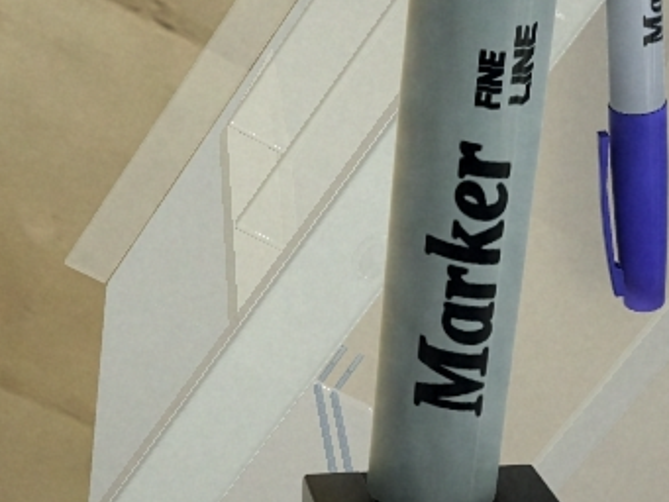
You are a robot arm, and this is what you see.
the marker @ (485,71) distance to camera: 13.3 centimeters
point (399,306) distance to camera: 14.7 centimeters
point (411,379) distance to camera: 15.0 centimeters
point (409,418) distance to camera: 15.2 centimeters
point (6,371) distance to camera: 36.7 centimeters
point (507,75) distance to camera: 13.3 centimeters
viewer distance to point (650,36): 33.0 centimeters
camera depth of point (418,438): 15.2 centimeters
